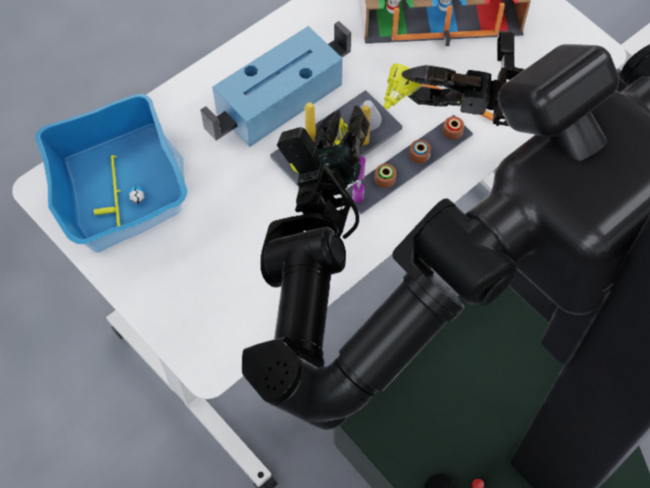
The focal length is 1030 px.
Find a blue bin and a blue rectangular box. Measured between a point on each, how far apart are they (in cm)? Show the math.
Blue bin: at (144, 158), depth ≈ 202.2 cm
Blue rectangular box: at (285, 91), depth ≈ 202.8 cm
Offset across the image ≈ 30.7 cm
Depth offset = 202.8 - 202.2 = 0.6 cm
Total distance = √(offset across the image² + depth offset²) = √(30.7² + 0.6²) = 30.7 cm
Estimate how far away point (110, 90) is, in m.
3.038
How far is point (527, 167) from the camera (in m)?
1.434
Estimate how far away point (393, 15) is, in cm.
225.1
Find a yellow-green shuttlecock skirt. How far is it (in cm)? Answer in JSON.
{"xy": [401, 82], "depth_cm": 188.1}
